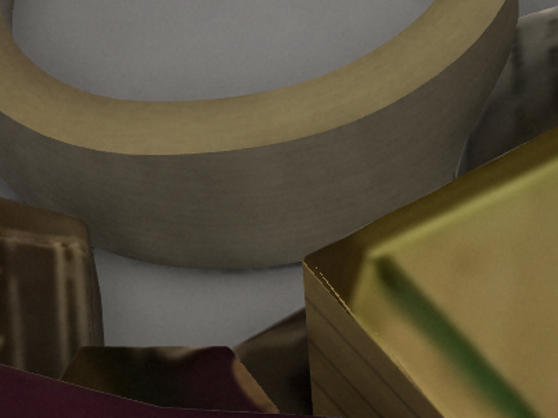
How far does the spot at pixel (421, 356) lie from the point of view of this shot, in centimetres? No need to be exact. Don't use digits. Answer: Thirty-nine centimetres
How much deeper does the spot at pixel (18, 74) sit in the image than the spot at pixel (398, 339), in centimetres? No need to be exact. Don't use digits. Answer: Eight centimetres
For this image, determine the depth of the spot at pixel (28, 89). [centimetres] No need to be exact. Don't use digits. Answer: Forty-seven centimetres
Can you tell how far the spot at pixel (33, 291) is from the camera, in centimetres? No need to be exact. Don't use digits. Answer: Forty-five centimetres
The spot at pixel (105, 188) — depth, in centimetres? No need to be exact. Don't use digits. Answer: Forty-seven centimetres
